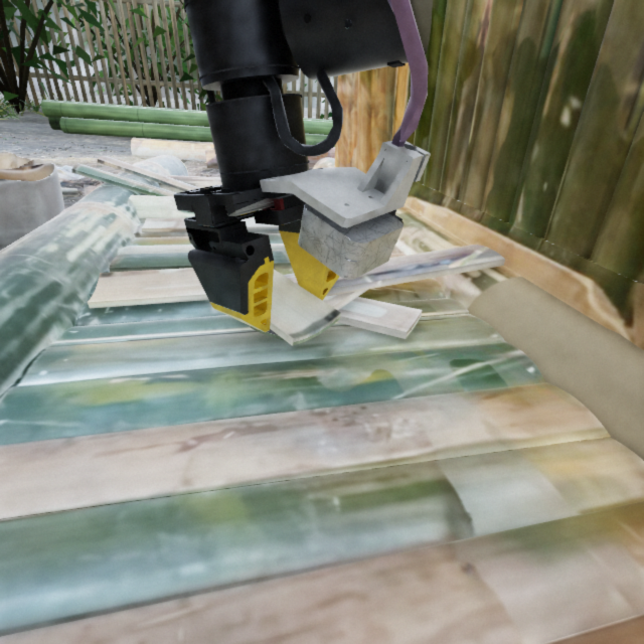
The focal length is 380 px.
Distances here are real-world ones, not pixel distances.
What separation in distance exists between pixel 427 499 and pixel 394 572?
1.58 inches

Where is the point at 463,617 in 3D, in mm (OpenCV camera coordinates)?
(54, 112, 145)

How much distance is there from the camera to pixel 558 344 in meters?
0.288

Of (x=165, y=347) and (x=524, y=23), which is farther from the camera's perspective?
(x=524, y=23)

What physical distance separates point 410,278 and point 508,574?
256mm

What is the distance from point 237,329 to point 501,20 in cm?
40.2

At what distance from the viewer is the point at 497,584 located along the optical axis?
15.5cm

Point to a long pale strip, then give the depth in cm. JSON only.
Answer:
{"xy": [157, 226], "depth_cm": 53.4}

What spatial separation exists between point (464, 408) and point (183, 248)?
0.394 m

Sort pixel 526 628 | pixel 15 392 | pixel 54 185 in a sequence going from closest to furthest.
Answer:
pixel 526 628 → pixel 15 392 → pixel 54 185

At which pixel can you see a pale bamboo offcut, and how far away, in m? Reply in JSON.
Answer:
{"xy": [306, 312], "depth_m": 0.288}

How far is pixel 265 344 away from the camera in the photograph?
304 millimetres

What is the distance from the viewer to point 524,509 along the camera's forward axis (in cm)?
18.8

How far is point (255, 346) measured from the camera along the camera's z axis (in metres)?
0.301

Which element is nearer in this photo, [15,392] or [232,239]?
[232,239]

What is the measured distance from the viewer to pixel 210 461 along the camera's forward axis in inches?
7.93

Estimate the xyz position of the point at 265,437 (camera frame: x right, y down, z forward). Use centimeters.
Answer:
(-3.2, 6.6, 21.7)

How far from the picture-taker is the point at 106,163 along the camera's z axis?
72.4cm

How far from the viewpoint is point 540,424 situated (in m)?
0.238

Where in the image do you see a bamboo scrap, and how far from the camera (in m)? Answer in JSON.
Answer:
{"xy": [146, 292], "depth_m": 0.371}
